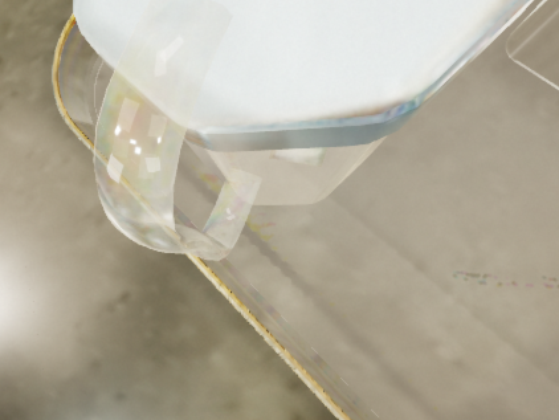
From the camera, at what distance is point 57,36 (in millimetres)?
188

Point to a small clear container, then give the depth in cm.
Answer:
(146, 64), 3.9 cm

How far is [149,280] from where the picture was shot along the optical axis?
16.9cm

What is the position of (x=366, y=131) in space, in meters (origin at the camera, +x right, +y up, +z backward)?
(0.011, 0.012, -0.071)

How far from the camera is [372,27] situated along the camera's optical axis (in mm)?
69

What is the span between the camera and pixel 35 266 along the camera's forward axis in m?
0.17

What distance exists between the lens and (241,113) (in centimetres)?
6.6

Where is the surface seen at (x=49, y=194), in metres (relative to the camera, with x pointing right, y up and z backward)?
(-0.114, 0.007, -0.174)

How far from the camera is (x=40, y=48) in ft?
0.61

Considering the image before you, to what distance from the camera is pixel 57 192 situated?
0.17 metres

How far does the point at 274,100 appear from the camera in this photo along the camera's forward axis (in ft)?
0.22
